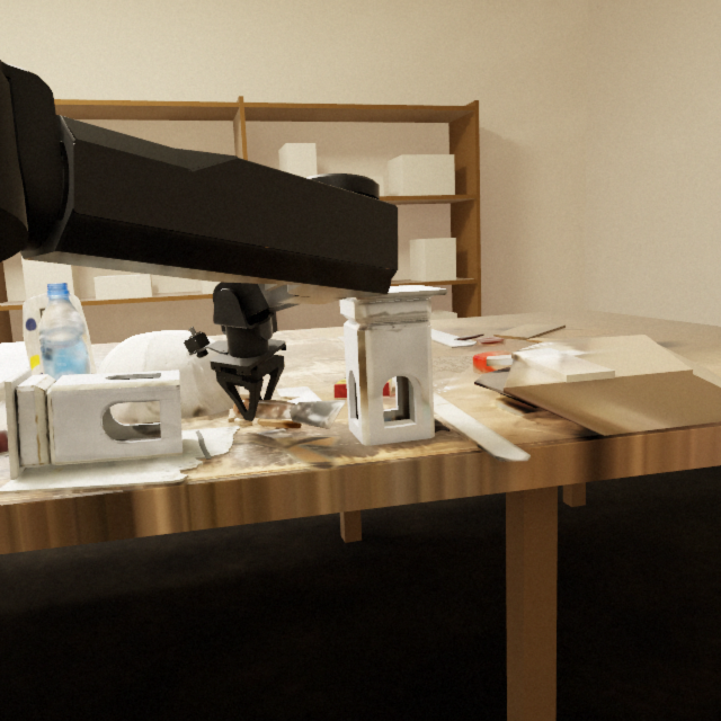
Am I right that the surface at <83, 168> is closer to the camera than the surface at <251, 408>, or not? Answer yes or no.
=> Yes
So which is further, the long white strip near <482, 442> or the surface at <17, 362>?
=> Depth comparison of the long white strip near <482, 442> and the surface at <17, 362>: the farther is the surface at <17, 362>.
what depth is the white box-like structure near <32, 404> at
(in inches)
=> Measured from the camera, the white box-like structure near <32, 404> is 32.5 inches away.
